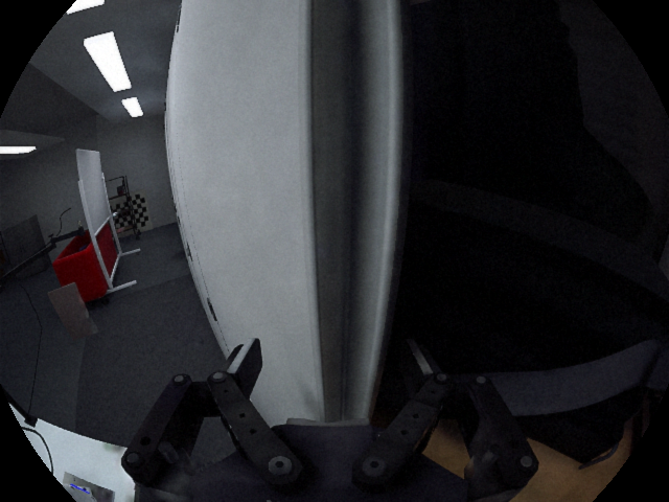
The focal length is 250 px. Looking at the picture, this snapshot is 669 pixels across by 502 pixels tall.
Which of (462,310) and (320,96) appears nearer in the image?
(320,96)

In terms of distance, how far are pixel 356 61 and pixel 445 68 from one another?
526mm

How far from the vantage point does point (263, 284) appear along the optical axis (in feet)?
0.496

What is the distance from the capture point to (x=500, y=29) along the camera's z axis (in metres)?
0.266

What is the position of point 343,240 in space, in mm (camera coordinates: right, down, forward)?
(3, -4, 94)

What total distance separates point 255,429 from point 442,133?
58.1 cm

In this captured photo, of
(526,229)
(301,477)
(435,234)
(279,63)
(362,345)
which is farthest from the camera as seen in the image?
(435,234)

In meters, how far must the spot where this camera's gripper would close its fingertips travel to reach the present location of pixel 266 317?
0.053

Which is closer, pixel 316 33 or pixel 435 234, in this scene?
pixel 316 33

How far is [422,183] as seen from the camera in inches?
16.59

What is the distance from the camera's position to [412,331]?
25.8 cm

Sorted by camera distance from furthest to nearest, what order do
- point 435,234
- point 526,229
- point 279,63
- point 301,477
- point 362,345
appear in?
point 435,234
point 526,229
point 362,345
point 279,63
point 301,477

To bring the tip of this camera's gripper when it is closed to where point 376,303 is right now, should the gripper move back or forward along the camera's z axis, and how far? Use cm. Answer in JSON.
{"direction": "back", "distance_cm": 5.5}

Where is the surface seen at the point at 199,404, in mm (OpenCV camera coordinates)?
(-61, 69, 85)

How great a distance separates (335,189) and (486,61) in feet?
1.725

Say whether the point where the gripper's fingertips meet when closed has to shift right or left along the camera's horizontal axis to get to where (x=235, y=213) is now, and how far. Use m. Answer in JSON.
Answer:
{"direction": "left", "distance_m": 0.066}

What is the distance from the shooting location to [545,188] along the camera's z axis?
0.330 meters

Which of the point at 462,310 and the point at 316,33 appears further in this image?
the point at 462,310

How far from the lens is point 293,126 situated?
77 millimetres

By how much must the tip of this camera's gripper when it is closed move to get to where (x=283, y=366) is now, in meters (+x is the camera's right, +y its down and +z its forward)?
(-0.038, 0.033, 0.029)

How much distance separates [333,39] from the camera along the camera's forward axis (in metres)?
0.060

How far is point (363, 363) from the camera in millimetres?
117

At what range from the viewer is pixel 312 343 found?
0.116 meters

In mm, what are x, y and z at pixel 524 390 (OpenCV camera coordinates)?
(164, 121, 146)

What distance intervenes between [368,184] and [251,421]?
9.0 cm

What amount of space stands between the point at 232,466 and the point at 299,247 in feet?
0.277

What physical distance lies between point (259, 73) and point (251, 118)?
0.023 meters
